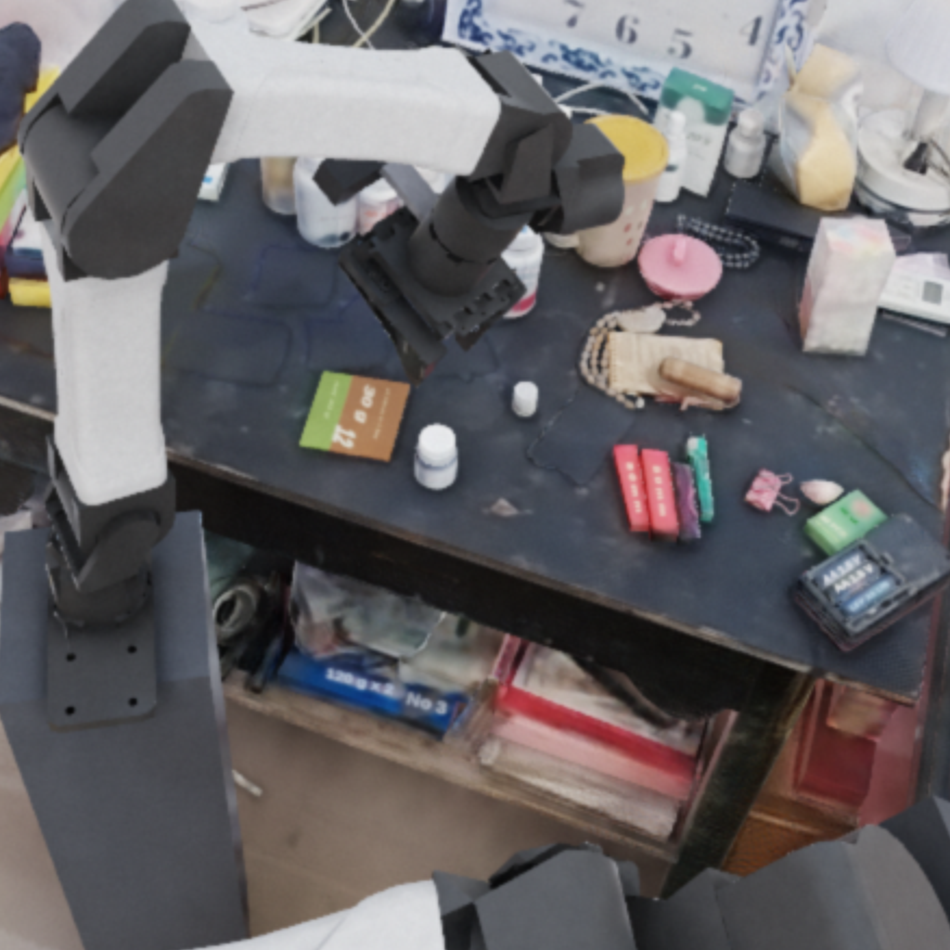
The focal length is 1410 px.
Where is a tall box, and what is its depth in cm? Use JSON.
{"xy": [833, 285], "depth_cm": 119.5}
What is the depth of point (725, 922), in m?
0.455
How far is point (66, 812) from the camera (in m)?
1.071
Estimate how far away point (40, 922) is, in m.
1.508
